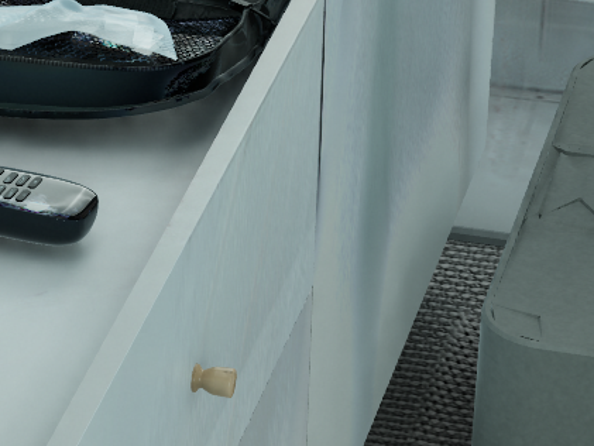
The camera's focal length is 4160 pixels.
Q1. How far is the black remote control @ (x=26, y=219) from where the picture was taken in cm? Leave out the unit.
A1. 227

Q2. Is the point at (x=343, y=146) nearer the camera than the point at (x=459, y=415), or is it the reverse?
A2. point at (x=343, y=146)

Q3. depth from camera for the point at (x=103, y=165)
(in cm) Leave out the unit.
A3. 238

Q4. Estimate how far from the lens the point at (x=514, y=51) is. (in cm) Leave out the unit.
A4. 381

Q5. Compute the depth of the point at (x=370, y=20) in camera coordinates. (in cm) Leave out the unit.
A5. 276

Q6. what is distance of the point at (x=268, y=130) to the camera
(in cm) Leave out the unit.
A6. 246

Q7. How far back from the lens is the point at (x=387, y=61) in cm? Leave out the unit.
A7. 286

